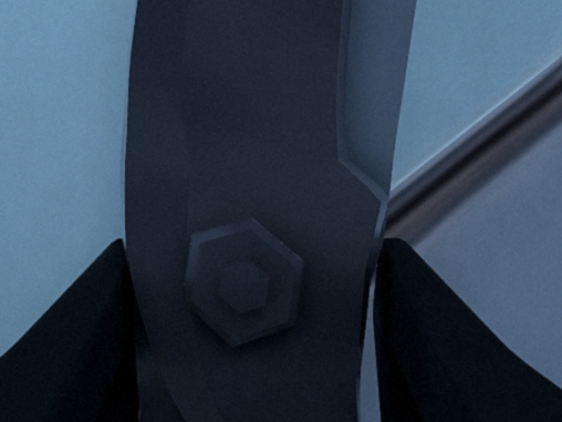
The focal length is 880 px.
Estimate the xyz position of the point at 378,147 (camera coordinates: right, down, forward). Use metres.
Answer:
(0.012, -0.008, 0.108)

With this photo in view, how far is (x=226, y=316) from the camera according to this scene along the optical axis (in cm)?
9.9

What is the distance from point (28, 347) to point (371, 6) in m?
0.06

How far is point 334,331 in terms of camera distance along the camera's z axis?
0.11 m

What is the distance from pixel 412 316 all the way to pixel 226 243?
0.072 ft

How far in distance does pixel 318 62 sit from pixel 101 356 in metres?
0.04

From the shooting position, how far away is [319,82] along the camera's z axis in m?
0.10

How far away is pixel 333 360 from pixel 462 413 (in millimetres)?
33

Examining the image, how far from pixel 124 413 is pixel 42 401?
0.108 ft

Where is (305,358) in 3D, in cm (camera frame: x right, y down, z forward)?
(0.3, 1.7, 10.5)

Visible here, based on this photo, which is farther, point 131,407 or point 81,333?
point 131,407

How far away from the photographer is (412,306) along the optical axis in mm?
94

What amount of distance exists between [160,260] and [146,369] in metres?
0.02

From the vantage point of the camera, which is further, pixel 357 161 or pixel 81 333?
pixel 357 161

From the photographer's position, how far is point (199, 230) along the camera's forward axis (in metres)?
0.10

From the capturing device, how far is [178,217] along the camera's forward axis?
0.331 ft

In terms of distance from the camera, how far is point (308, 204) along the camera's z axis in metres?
0.10

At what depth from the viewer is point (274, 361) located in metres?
0.10

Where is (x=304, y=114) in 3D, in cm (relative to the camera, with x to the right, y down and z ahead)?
(0.3, -1.1, 10.3)

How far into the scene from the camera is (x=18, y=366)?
0.262 feet
